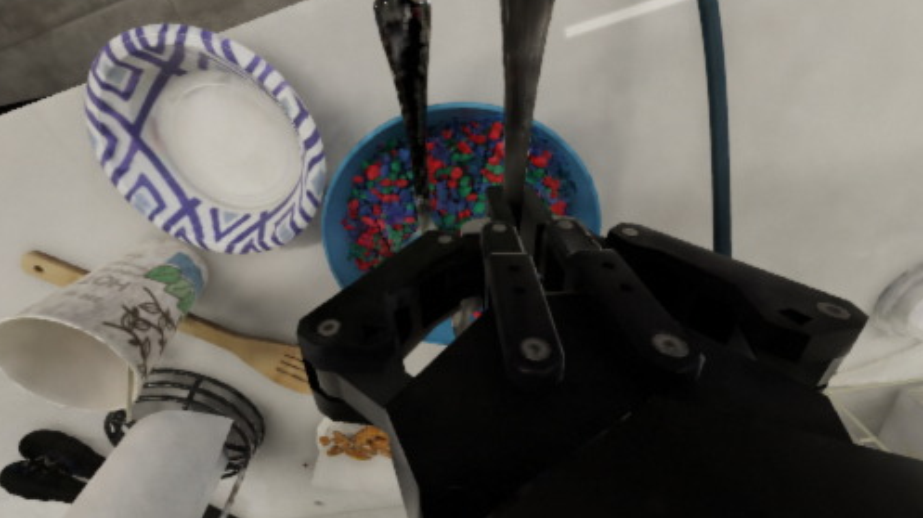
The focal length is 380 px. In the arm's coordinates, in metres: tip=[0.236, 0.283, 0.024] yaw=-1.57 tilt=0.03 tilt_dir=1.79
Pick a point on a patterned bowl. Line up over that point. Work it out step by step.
Patterned bowl: at (147, 91)
Going straight down, the gripper lands at: (488, 152)
Gap right in the image ≈ -0.220 m
Gap up in the image ≈ 0.039 m
Image right, in the arm's axes = (cos(yaw), sin(yaw)) = (cos(-1.57), sin(-1.57)) = (0.001, -1.000)
Image up, in the arm's axes = (-sin(yaw), cos(yaw)) = (1.000, 0.001)
Move = gap right × image right + gap up × image up = -0.220 × (0.001, -1.000) + 0.039 × (1.000, 0.001) = (0.039, 0.220) m
Target = tip + move = (0.236, 0.283) + (0.039, 0.220) = (0.275, 0.503) m
Distance to move = √(0.039² + 0.220²) = 0.223 m
Lined up before the move (within 0.02 m)? 0.223 ≥ 0.02, so no
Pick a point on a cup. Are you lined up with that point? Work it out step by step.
Cup: at (123, 322)
Going straight down, the gripper lands at: (488, 152)
Gap right in the image ≈ -0.235 m
Gap up in the image ≈ -0.087 m
Image right, in the arm's axes = (cos(yaw), sin(yaw)) = (cos(-1.57), sin(-1.57)) = (0.001, -1.000)
Image up, in the arm's axes = (-sin(yaw), cos(yaw)) = (1.000, 0.001)
Move = gap right × image right + gap up × image up = -0.235 × (0.001, -1.000) + (-0.087) × (1.000, 0.001) = (-0.087, 0.235) m
Target = tip + move = (0.236, 0.283) + (-0.087, 0.235) = (0.149, 0.518) m
Distance to move = √((-0.087)² + 0.235²) = 0.251 m
Lined up (within 0.02 m)? 0.251 ≥ 0.02, so no
